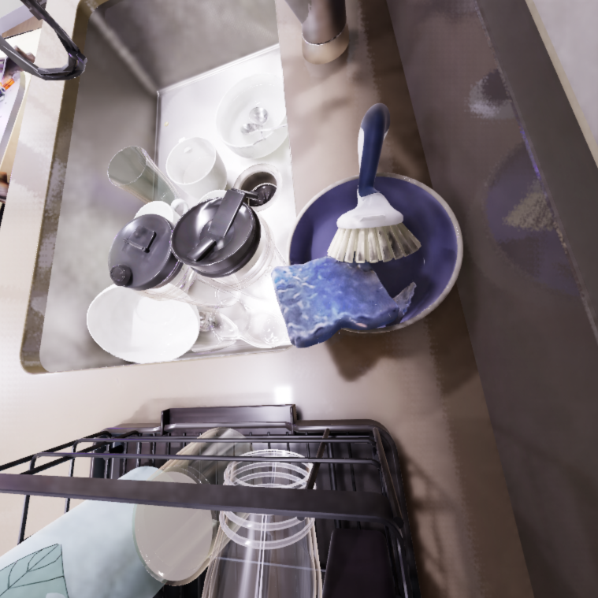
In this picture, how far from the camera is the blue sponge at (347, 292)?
Looks like 6.2 in.

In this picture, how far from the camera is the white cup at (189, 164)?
Looks like 20.0 in.

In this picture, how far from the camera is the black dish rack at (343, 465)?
Looks like 7.3 in.

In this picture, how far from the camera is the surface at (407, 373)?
Looks like 7.5 in.

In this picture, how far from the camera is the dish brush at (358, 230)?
Looks like 6.5 in.

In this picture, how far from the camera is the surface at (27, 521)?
Looks like 9.9 in.

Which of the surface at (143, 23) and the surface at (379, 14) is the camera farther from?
The surface at (143, 23) is the more distant one.

